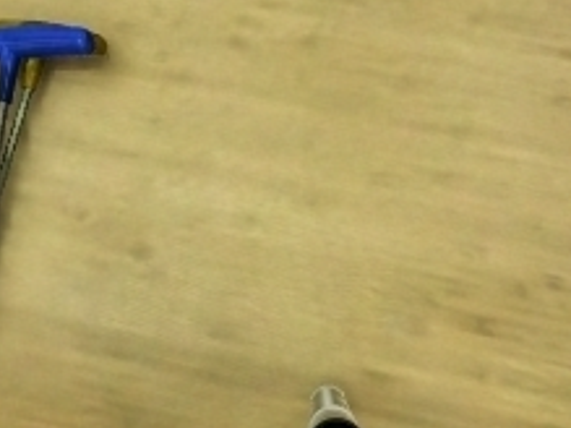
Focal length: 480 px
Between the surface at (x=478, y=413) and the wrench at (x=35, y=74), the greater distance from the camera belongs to the wrench at (x=35, y=74).
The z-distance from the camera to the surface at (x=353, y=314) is 0.259 metres.
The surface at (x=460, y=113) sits 0.286 metres from the camera.
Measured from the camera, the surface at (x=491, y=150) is 0.279 metres away.
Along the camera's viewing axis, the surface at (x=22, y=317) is 0.270 metres out.
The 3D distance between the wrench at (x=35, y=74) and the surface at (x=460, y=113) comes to 0.257 metres.
